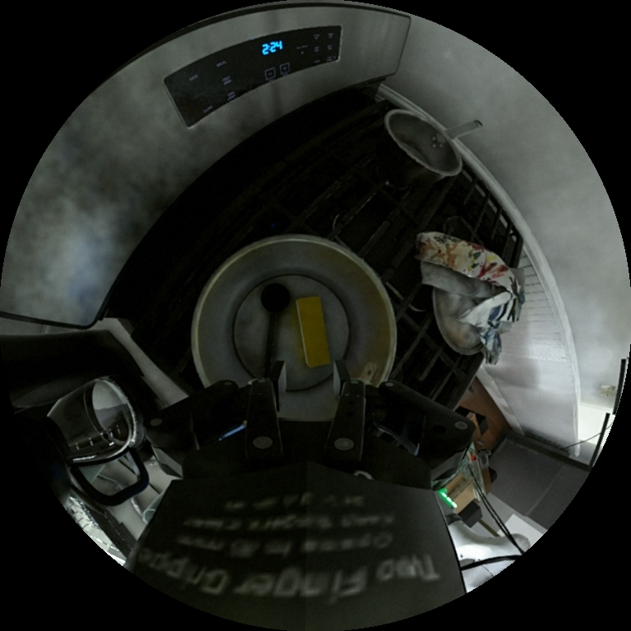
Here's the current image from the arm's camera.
The left-right offset of the yellow block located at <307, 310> with respect to the end effector is 0.5 cm left.
Taken left-right from the claw, the patterned cloth located at <472, 263> is located 23.3 cm right.
Horizontally, the grate located at <239, 201> is offset from the gripper to the left.
To land the fingertips on pixel <176, 320>, translate the gripper 19.3 cm left, 2.3 cm up and 10.9 cm forward.
Out of pixel <133, 408> and pixel <345, 123>, the TCP is closer to pixel <133, 408>.
In the gripper's forward direction, the gap from the tips to the grate located at <239, 201> measures 14.2 cm.
In camera coordinates, the patterned cloth located at <472, 263> has a depth of 25.4 cm.
